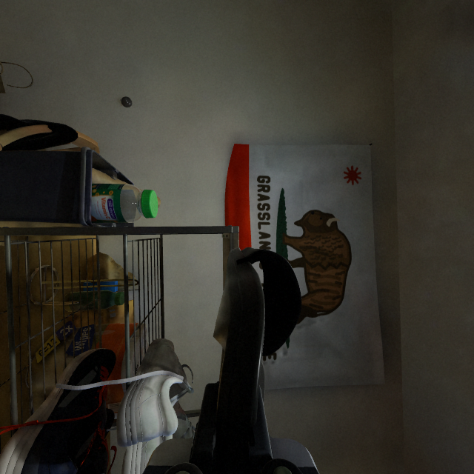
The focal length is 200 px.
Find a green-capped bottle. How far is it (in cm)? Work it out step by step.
Position in the image: (104, 204)
Edge pixels: (118, 183), (118, 222)
Span in the image = 222 − 183 = 39 px
Physical span ≈ 7.7 cm
Distance = focal length × physical span / span in the image = 200 × 7.7 / 39 = 39.5 cm
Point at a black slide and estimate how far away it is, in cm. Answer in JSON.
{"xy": [242, 309], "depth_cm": 10.8}
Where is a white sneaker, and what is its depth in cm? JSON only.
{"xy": [142, 399], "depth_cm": 34.7}
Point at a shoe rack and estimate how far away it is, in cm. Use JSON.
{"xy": [231, 232], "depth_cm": 39.8}
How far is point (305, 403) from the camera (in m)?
1.147
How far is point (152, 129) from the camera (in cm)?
108.4
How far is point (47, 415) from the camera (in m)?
0.387
